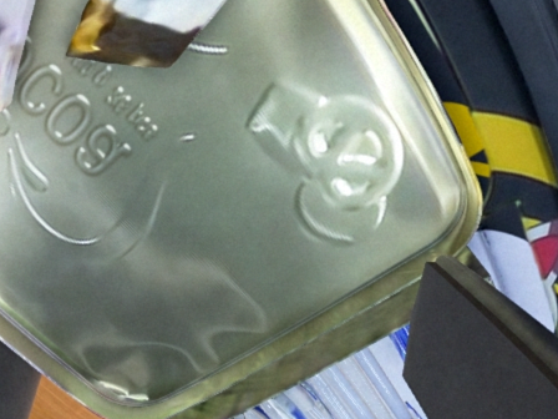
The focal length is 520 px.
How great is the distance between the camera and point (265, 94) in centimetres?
19.9

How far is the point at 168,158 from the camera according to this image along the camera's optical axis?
0.205 meters

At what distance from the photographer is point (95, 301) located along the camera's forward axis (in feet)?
0.756

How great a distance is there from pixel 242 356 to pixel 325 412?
0.196 ft

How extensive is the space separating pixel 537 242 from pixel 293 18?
169 millimetres

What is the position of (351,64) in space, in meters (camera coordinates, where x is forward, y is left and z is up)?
(0.198, -0.029, 0.057)

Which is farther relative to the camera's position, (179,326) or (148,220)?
(179,326)

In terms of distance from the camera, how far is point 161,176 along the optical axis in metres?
0.208

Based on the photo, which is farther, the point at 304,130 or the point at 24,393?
the point at 24,393

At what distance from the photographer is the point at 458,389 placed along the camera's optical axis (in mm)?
74

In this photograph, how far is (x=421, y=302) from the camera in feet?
0.301

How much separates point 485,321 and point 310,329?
0.596 feet

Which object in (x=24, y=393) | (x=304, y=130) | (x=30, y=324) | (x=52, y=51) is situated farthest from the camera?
(x=24, y=393)

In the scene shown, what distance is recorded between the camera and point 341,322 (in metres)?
0.238

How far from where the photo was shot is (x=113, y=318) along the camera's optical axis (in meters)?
0.236

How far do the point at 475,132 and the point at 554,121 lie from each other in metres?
0.040

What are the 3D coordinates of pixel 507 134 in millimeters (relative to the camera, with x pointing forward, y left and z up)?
(222, -105, 37)

